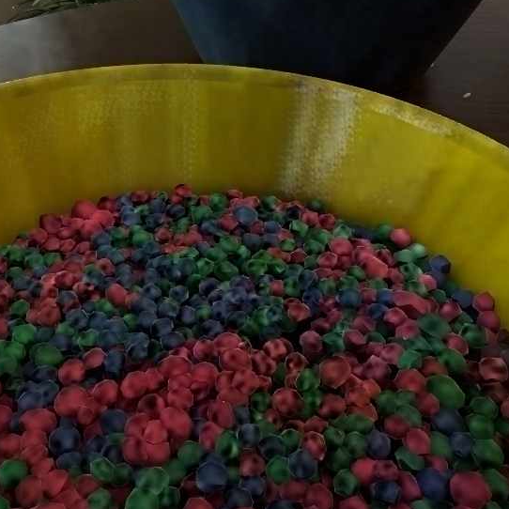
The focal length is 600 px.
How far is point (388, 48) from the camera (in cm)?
24.6
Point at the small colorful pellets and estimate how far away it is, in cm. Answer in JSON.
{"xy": [300, 443], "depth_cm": 10.9}
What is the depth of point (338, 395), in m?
0.12
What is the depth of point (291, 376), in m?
0.12
